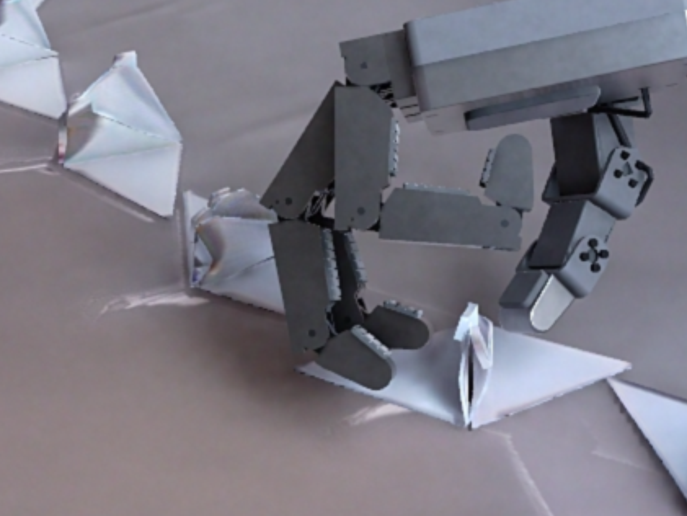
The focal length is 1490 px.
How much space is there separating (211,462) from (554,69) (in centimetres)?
20.4

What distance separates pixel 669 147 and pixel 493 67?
0.290 metres

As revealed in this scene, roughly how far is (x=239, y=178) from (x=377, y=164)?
0.224 metres

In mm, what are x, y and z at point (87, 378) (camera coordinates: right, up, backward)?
(-109, -51, -631)

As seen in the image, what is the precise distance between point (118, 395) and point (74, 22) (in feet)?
1.130

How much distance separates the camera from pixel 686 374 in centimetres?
65.0

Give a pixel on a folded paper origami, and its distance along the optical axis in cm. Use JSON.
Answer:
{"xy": [542, 371], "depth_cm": 64.4}

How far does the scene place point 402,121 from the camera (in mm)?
813

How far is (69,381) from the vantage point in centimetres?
62.9

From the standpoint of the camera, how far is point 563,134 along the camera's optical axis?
2.124 ft

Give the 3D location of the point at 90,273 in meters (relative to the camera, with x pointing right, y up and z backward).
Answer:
(-0.118, -0.007, -0.690)

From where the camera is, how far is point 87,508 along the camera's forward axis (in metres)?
0.571

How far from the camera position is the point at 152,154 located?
0.772m

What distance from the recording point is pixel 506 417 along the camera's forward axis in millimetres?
623

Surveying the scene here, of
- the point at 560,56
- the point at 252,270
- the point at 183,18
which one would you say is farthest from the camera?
the point at 183,18

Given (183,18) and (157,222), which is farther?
(183,18)

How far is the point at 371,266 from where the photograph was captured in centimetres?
70.3

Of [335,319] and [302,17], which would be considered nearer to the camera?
[335,319]
